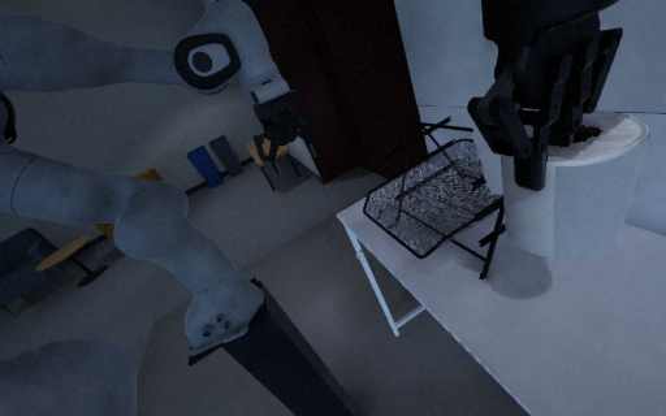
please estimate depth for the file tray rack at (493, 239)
Measured from the camera, the file tray rack at (493, 239) is 496 mm away.
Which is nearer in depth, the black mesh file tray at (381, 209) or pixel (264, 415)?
Checking the black mesh file tray at (381, 209) against pixel (264, 415), the one with less depth is the black mesh file tray at (381, 209).
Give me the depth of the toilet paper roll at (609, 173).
Along the camera's viewing axis, the toilet paper roll at (609, 173) is 203 mm out.
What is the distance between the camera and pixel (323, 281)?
The distance between the lens and pixel (323, 281) is 1789 mm.
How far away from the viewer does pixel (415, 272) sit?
Seen from the camera, pixel (415, 272) lies at a depth of 606 mm.
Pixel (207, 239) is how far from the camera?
Relative to the camera, pixel (207, 239) sits at a depth of 607 mm.
